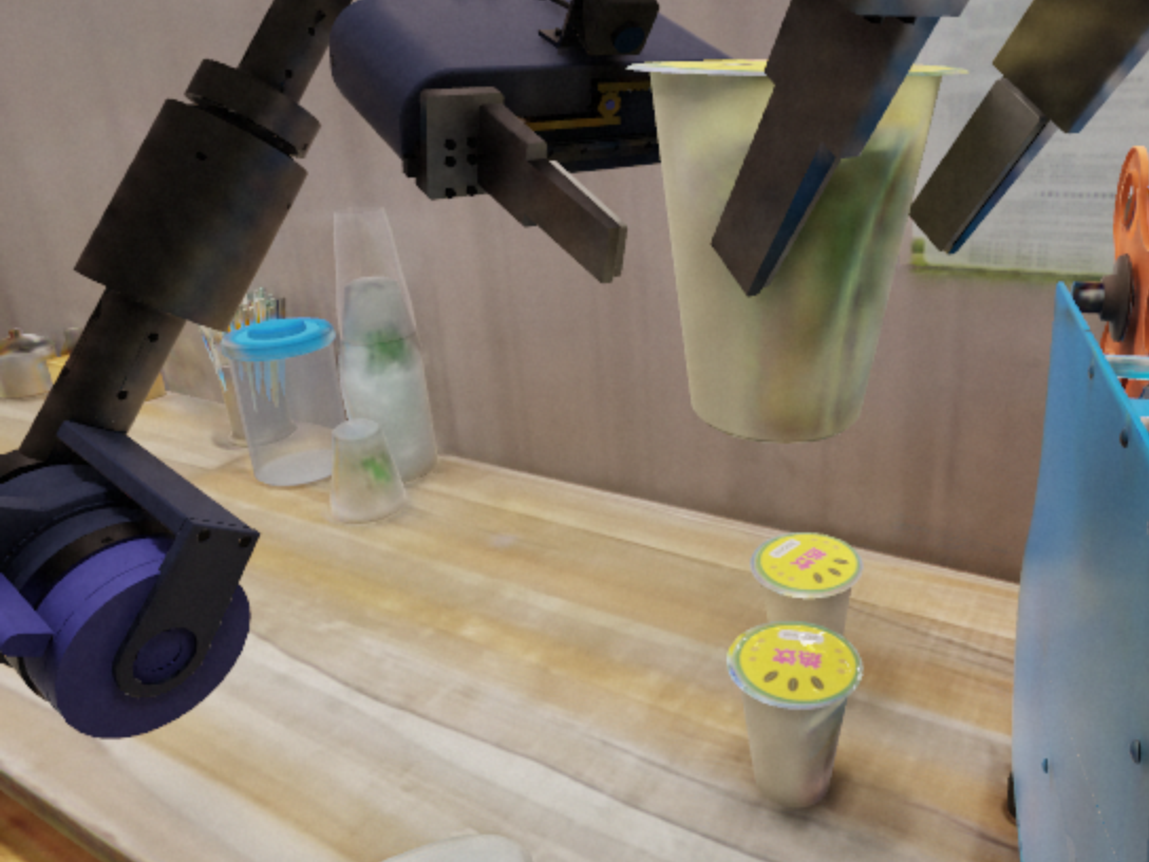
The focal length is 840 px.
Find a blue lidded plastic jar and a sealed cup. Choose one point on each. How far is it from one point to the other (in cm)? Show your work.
Blue lidded plastic jar: at (281, 436), depth ≈ 110.1 cm
Sealed cup: at (786, 721), depth ≈ 55.9 cm
Difference across the image ≈ 60.5 cm
Depth difference = 110.1 − 55.9 = 54.2 cm
Straight-line distance = √(difference across the image² + depth difference²) = √(60.5² + 54.2²) = 81.2 cm
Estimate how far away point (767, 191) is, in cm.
19.4
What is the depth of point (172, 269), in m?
0.396
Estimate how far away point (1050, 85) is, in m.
0.213
